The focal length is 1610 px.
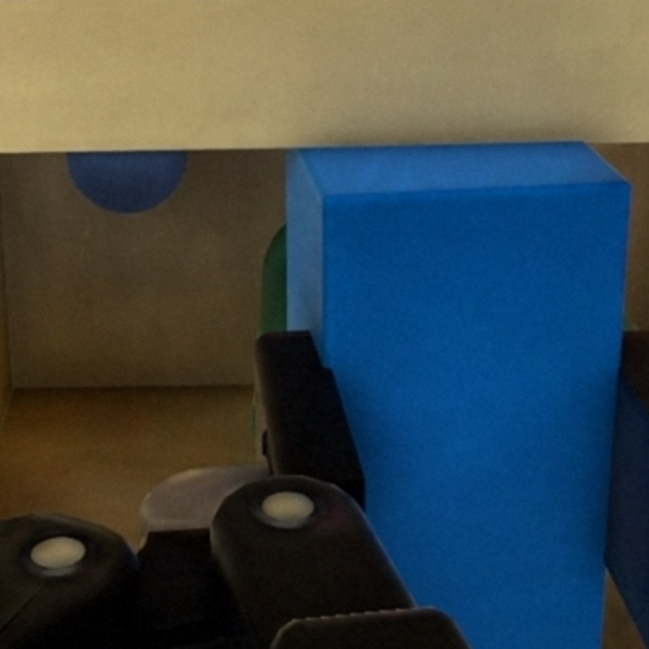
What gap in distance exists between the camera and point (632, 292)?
0.985 feet

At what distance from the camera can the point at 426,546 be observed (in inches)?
6.55

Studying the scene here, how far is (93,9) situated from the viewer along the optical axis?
0.160 metres

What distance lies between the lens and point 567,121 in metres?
0.167

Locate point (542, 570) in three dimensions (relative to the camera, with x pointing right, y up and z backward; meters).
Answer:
(0.022, -0.025, -0.169)

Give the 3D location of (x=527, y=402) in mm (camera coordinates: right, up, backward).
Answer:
(20, -8, -162)

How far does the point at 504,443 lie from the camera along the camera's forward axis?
163mm

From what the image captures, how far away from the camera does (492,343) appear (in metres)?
0.159

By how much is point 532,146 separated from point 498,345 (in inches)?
0.86

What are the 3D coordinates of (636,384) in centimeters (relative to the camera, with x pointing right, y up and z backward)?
(3.0, -0.6, -15.8)

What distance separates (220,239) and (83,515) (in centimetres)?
6.4

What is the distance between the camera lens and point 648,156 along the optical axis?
29.1 cm

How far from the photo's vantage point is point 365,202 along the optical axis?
15.2cm

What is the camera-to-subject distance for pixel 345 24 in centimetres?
16.2
